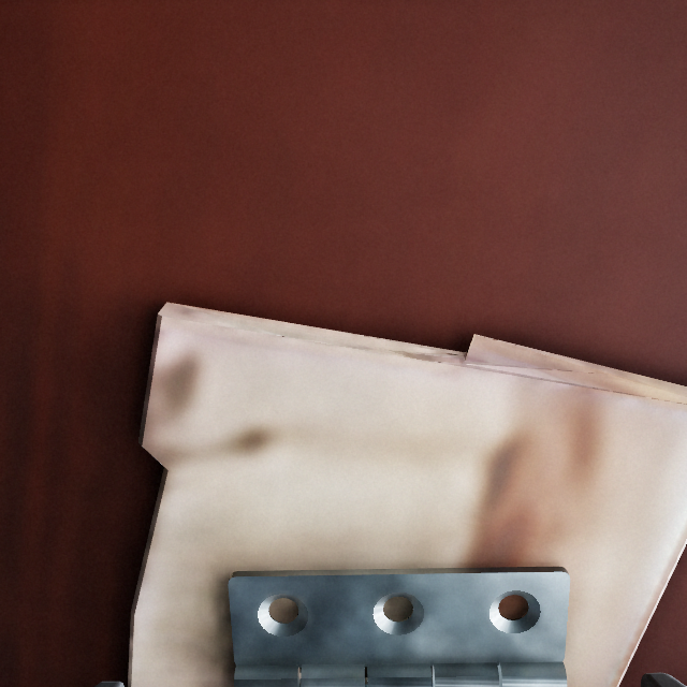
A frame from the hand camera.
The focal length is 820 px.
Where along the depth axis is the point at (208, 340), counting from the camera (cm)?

10.2

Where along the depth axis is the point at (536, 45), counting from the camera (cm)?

9.7

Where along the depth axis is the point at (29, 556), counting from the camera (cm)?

12.0

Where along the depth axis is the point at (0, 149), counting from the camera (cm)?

10.2

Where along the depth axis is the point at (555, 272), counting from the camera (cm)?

10.6

